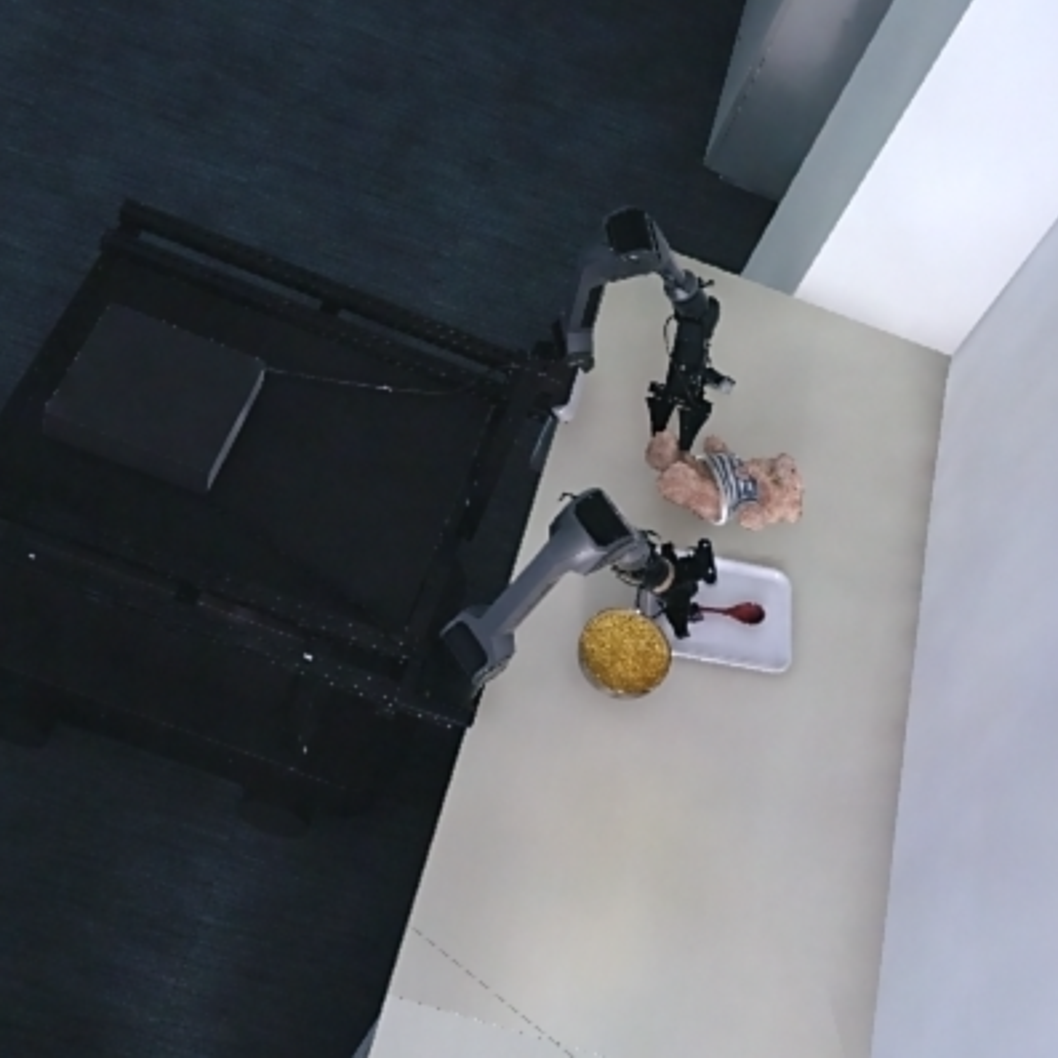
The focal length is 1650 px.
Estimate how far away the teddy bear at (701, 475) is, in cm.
288.0
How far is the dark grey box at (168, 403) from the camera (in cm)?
246.1
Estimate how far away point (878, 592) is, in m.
2.896
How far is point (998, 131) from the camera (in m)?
2.801
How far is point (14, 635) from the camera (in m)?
2.864
